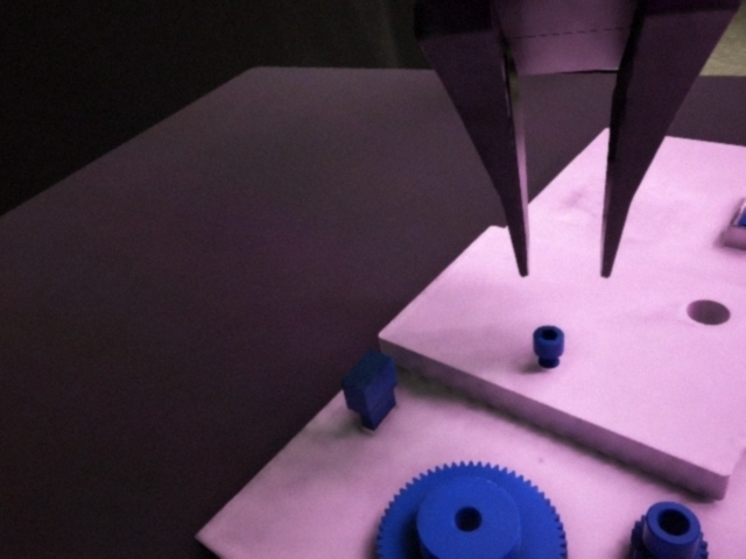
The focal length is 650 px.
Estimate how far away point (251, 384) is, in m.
0.315
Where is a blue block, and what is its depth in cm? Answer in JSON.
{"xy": [359, 382], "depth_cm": 25.8}
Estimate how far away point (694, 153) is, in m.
0.418
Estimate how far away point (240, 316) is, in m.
0.362
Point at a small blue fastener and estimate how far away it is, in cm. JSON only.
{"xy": [547, 352], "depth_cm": 25.9}
